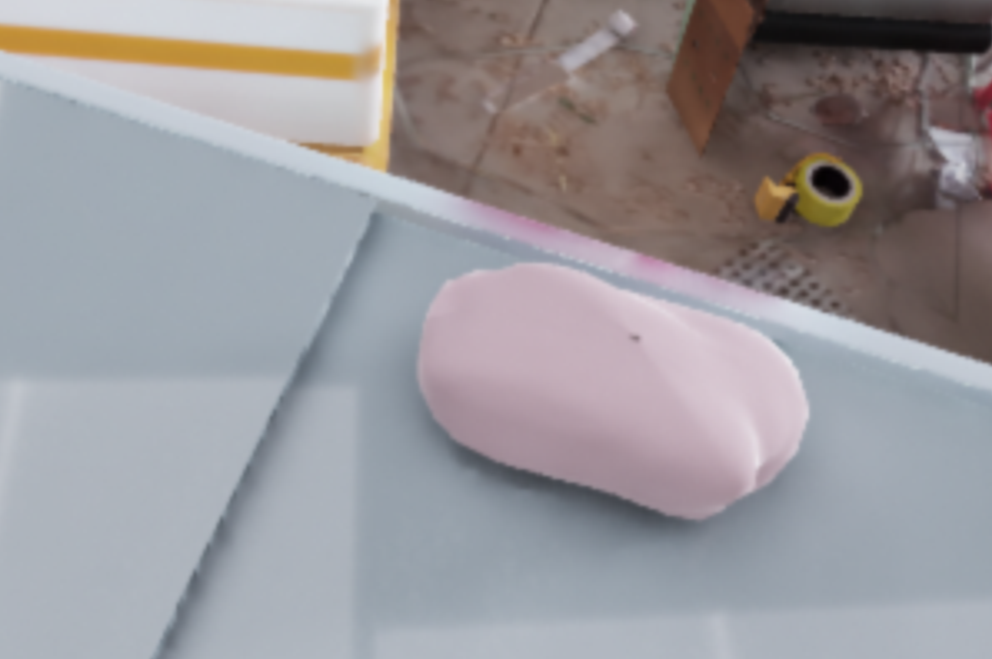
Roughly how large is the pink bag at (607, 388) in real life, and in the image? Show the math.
True span ≈ 26.3 cm
Edges: (422, 329), (795, 449)
Span in the image = √((795 - 422)² + (449 - 329)²) = 392 px
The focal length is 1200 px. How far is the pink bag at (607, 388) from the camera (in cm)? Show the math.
Distance from the camera = focal length × true span / span in the image = 1200 × 26.3 / 392 = 80.5 cm
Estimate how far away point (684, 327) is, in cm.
80.9
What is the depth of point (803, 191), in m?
1.972
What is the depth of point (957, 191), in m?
2.075
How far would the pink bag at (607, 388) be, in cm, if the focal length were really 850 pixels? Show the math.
Distance from the camera = focal length × true span / span in the image = 850 × 26.3 / 392 = 57.0 cm
